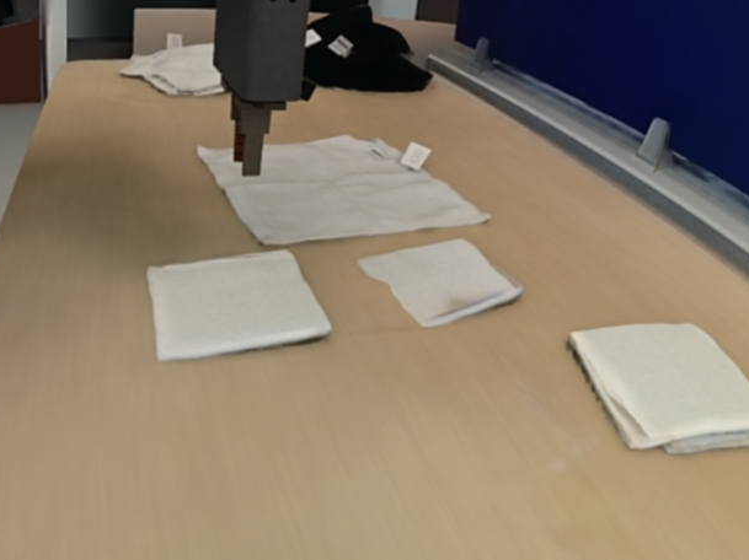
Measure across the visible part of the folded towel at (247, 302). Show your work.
Physical size ≈ 14.2 cm
Edges: (152, 315), (313, 294)
Size in the image = √((313 − 152)² + (315 − 294)²) = 162 px
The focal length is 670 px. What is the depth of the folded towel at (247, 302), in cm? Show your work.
Depth = focal length × physical size ÷ size in the image = 670 × 14.2 ÷ 162 = 58.7 cm
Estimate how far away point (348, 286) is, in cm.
63.7
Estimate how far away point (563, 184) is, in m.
0.964
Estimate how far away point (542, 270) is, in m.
0.702
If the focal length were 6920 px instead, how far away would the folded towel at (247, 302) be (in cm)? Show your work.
Depth = focal length × physical size ÷ size in the image = 6920 × 14.2 ÷ 162 = 606.6 cm
